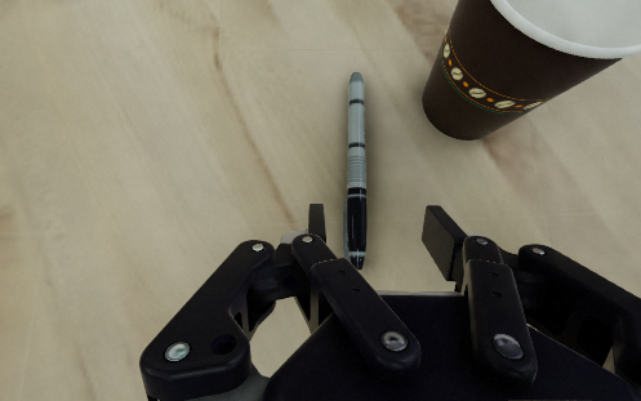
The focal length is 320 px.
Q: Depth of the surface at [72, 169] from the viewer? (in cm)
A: 20.7 cm
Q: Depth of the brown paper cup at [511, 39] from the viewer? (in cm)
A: 12.6 cm
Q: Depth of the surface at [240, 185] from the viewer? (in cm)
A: 20.9 cm
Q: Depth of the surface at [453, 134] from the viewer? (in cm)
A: 21.6 cm
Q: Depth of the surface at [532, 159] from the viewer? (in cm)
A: 22.0 cm
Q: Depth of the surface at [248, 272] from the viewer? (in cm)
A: 10.2 cm
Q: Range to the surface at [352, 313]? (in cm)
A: 7.9 cm
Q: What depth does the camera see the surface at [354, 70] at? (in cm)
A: 23.1 cm
